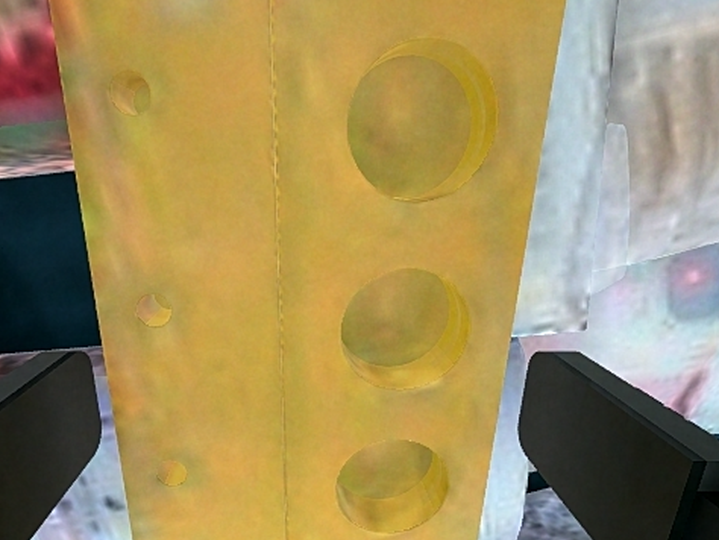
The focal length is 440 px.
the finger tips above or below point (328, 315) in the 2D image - Below.
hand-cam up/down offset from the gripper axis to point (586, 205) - 4cm up.
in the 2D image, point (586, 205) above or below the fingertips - Above.
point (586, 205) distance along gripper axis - 2cm.
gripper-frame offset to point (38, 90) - 5cm left, 6cm up, 1cm forward.
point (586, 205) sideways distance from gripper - 6cm right.
